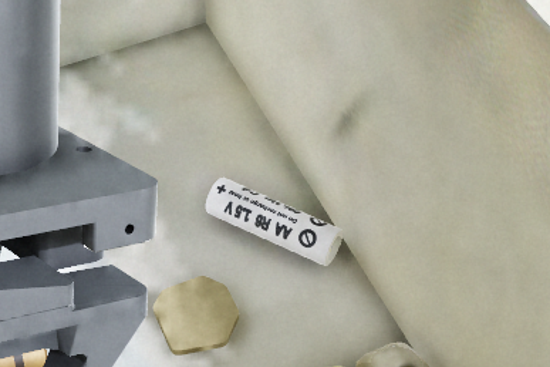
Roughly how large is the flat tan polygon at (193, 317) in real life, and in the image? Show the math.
Physical span ≈ 2.7 cm
Opposite edges: (160, 329), (234, 303)
Apparent span = √((234 - 160)² + (329 - 303)²) = 78 px
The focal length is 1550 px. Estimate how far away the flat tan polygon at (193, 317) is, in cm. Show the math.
Distance from the camera = focal length · physical span / apparent span = 1550 · 2.7 / 78 = 53.7 cm
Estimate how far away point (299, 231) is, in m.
0.543
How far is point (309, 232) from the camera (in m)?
0.542
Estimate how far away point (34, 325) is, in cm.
35.1
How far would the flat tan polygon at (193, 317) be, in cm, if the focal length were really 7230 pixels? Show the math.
Distance from the camera = focal length · physical span / apparent span = 7230 · 2.7 / 78 = 250.3 cm
